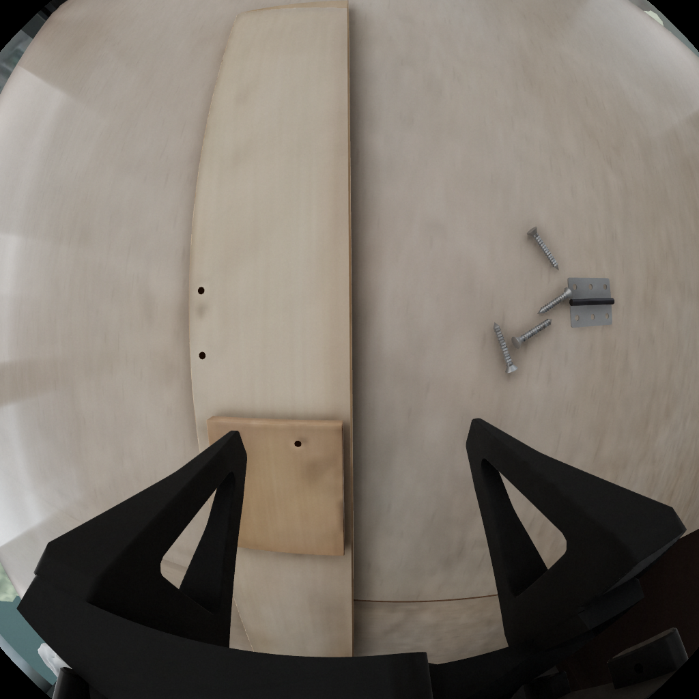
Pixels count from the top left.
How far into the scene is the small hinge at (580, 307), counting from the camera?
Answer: The small hinge at (580, 307) sits about 15.4 centimeters away.
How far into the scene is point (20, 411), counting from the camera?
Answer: Point (20, 411) sits about 17.2 centimeters away.
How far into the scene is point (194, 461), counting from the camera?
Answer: Point (194, 461) sits about 7.8 centimeters away.
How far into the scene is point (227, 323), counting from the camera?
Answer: Point (227, 323) sits about 14.7 centimeters away.
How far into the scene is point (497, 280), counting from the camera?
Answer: Point (497, 280) sits about 15.6 centimeters away.
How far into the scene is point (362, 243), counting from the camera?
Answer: Point (362, 243) sits about 15.6 centimeters away.
